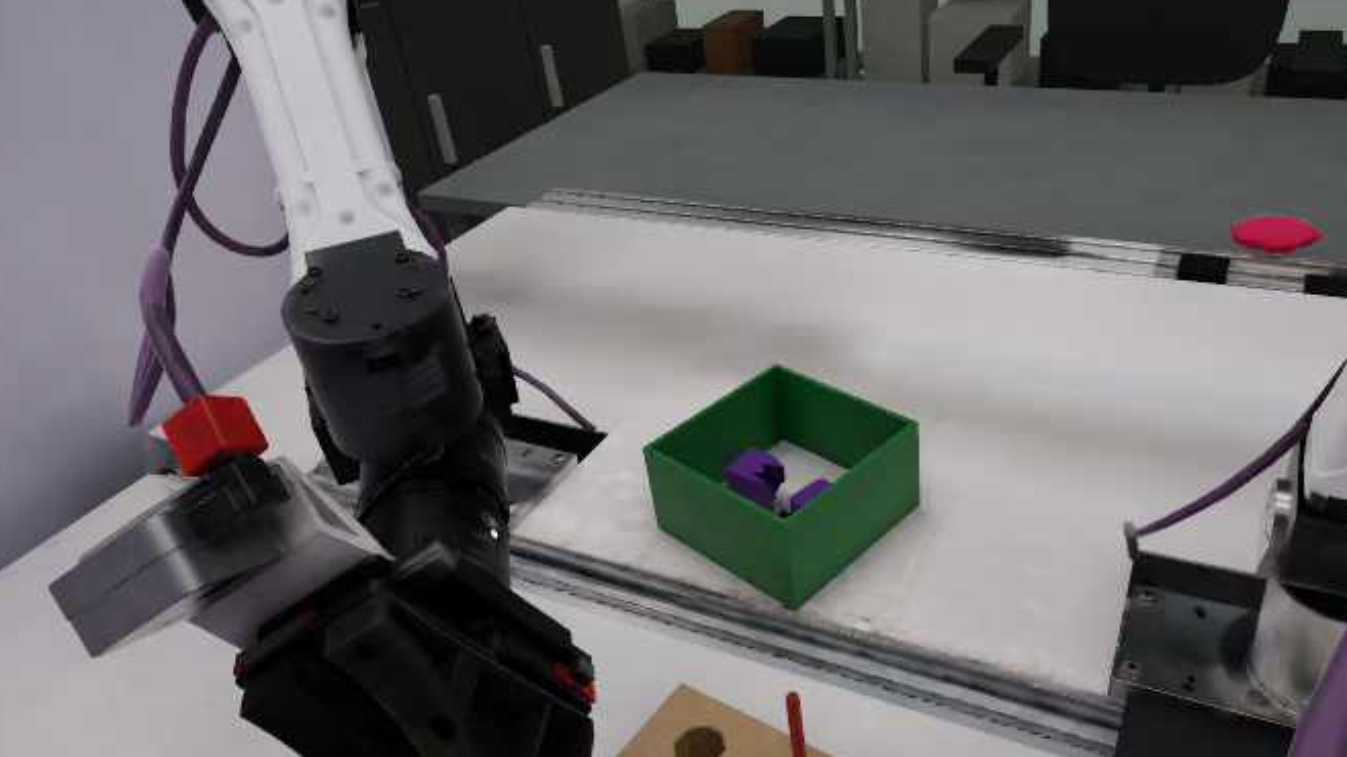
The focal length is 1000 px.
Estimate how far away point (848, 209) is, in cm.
124.1
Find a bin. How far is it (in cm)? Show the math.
Location: (821, 420)
Edges: (695, 550), (868, 401)
Apparent size = √((868 - 695)² + (550 - 401)²) = 228 px
Physical size ≈ 15.4 cm
Distance = focal length × physical size / apparent size = 1000 × 15.4 / 228 = 67.5 cm
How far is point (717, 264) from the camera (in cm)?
106.2
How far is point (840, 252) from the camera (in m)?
1.059
